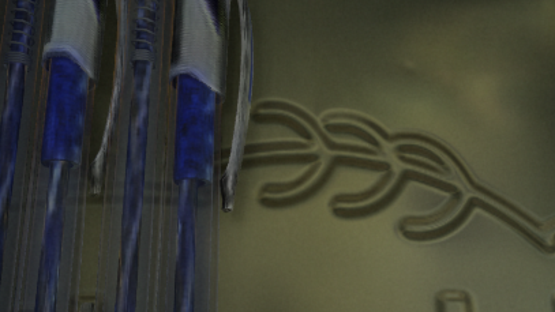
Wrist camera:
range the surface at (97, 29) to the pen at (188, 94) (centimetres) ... 2.2
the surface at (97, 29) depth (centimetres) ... 13.5
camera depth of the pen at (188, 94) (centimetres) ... 12.8
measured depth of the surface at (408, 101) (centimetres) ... 13.8
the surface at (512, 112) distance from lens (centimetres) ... 13.7
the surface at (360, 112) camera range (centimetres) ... 13.7
